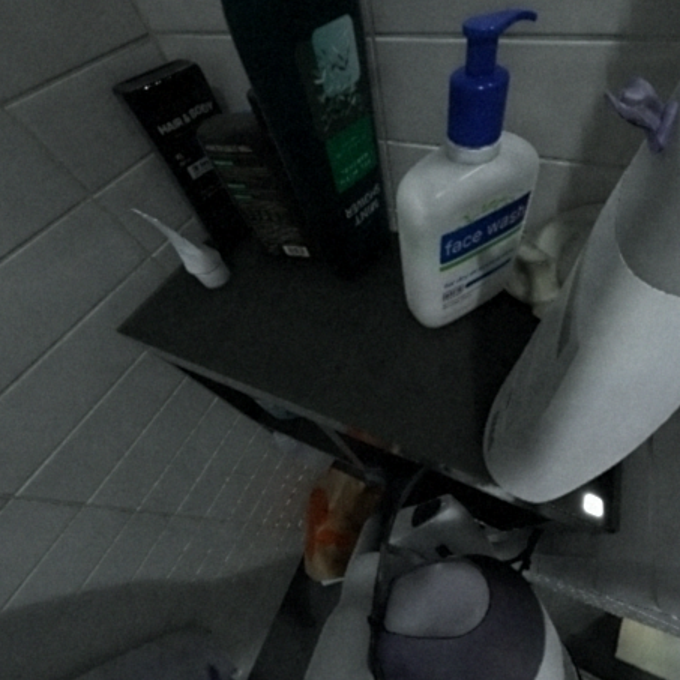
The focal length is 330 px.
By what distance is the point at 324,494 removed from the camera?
2.838 ft

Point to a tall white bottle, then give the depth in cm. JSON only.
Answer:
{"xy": [650, 302], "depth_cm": 5.7}

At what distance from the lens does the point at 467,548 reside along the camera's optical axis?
0.954 feet

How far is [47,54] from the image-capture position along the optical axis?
263 millimetres

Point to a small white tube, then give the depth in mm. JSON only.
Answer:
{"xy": [204, 258], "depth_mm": 338}

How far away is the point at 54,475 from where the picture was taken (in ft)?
1.299

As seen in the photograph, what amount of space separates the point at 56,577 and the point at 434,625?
1.344ft

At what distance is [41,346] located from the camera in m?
0.341

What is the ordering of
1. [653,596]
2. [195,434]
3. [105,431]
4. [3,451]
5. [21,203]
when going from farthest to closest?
[195,434]
[105,431]
[3,451]
[21,203]
[653,596]

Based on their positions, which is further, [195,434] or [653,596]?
[195,434]

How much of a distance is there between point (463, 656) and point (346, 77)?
1.115ft

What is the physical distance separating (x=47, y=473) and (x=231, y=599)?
568 mm

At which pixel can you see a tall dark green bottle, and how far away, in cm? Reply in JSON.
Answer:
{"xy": [282, 3], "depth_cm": 15.2}

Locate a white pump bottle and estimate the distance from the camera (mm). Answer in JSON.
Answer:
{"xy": [466, 242], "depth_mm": 198}

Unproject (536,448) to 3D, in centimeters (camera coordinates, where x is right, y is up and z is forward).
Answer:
(7.4, -3.6, 11.1)

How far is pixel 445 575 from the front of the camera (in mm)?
233

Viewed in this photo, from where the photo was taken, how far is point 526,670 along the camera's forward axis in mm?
180

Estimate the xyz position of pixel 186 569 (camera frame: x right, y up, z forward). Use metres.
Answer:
(-0.205, -0.341, 0.632)

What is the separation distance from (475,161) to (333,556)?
853 mm

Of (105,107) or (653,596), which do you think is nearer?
(653,596)

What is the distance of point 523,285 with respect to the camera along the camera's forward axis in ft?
0.857
